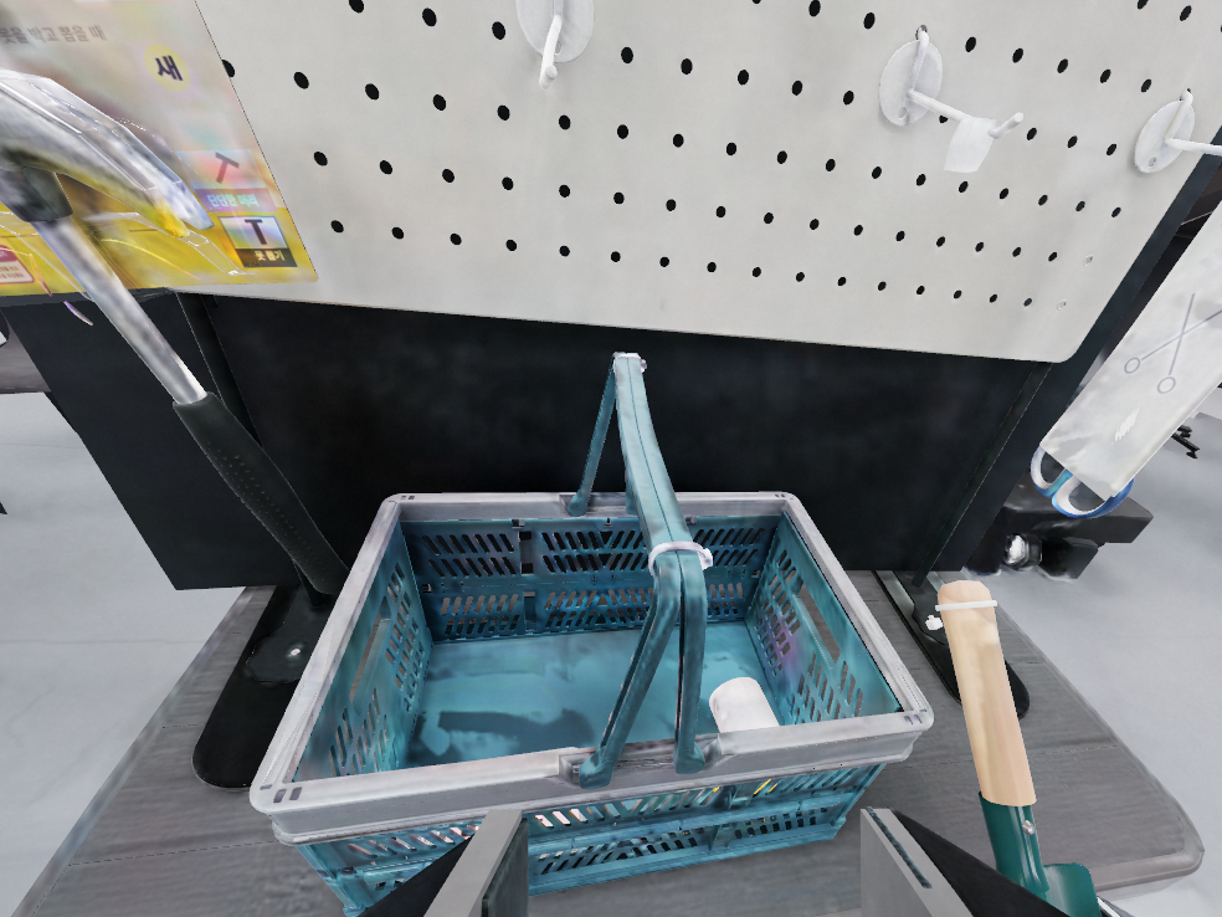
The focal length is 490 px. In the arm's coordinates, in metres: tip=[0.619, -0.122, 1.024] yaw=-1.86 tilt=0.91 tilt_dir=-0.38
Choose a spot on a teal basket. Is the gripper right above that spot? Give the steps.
Teal basket: pixel (533, 695)
Where the gripper would land: below the image
Error right in the image ~ -0.083 m
Error up in the image ~ 0.186 m
Image right, in the arm's axes = (cos(yaw), sin(yaw)) = (cos(-1.86), sin(-1.86)) = (-0.285, -0.958)
Image up, in the arm's axes = (-sin(yaw), cos(yaw)) = (0.958, -0.285)
Move = error right * image right + error up * image up = -0.083 * (-0.285, -0.958) + 0.186 * (0.958, -0.285) = (0.202, 0.027) m
New position = tip + move = (0.619, -0.122) + (0.202, 0.027) = (0.821, -0.095) m
Distance to move = sqrt(0.202**2 + 0.027**2) = 0.204 m
Lined up (within 0.02 m)? 0.204 >= 0.02, so no
